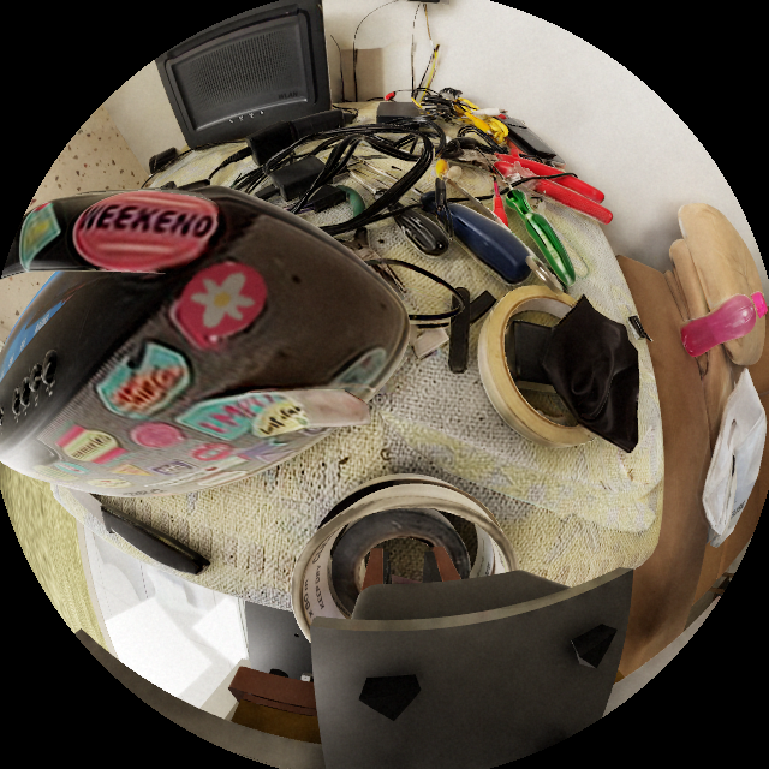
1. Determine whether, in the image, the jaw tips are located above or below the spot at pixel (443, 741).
above
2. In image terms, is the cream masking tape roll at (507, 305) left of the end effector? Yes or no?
no
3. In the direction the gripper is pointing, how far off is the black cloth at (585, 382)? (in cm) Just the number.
3.1
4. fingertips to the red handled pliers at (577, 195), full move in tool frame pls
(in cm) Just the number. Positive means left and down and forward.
-18.2, -26.0, 8.8
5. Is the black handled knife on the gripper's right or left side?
left
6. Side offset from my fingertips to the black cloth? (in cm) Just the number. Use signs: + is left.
-9.7
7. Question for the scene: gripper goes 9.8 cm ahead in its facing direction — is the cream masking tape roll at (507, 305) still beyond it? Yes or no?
no
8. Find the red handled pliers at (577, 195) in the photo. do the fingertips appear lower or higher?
lower
